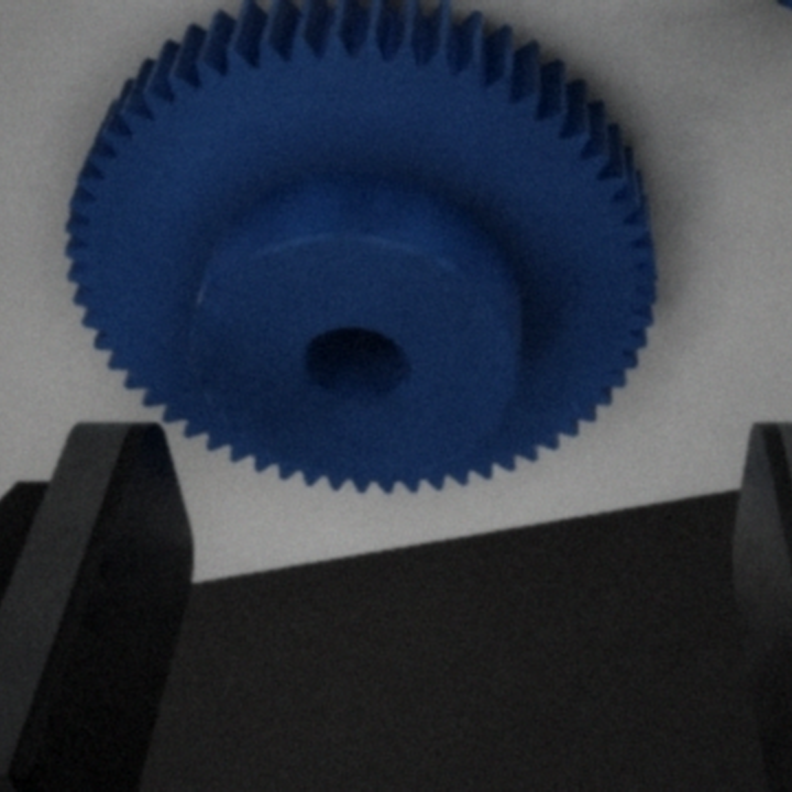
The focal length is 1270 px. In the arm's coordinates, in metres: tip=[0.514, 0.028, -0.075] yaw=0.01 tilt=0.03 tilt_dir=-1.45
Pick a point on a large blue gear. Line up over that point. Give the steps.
Large blue gear: at (240, 203)
Spot straight below the gripper: (465, 388)
Error right in the image ≈ -0.022 m
Error up in the image ≈ 0.016 m
Image right, in the arm's axes = (cos(yaw), sin(yaw)) = (cos(0.01), sin(0.01)) = (1.000, 0.010)
Image up, in the arm's axes = (-sin(yaw), cos(yaw)) = (-0.010, 1.000)
Move = error right · image right + error up · image up = -0.022 · (1.000, 0.010) + 0.016 · (-0.010, 1.000) = (-0.022, 0.016) m
Goal = tip + move = (0.514, 0.028) + (-0.022, 0.016) = (0.492, 0.044) m
Distance to move = √((-0.022)² + 0.016²) = 0.027 m
Lined up before moving (within 0.02 m)? 0.027 ≥ 0.02, so no
